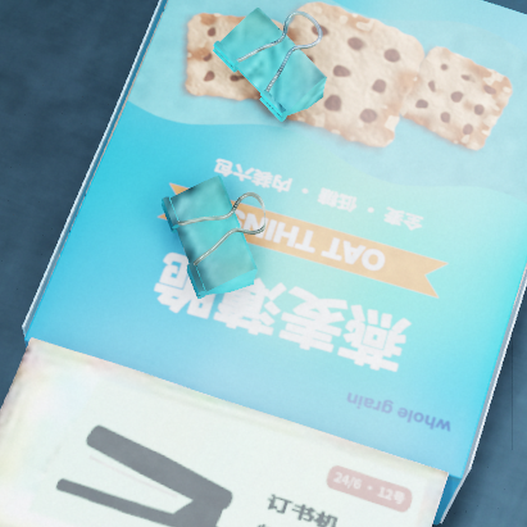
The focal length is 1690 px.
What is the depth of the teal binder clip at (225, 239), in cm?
50.8
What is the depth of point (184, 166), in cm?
51.5
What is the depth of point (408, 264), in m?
0.513
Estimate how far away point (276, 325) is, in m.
0.500
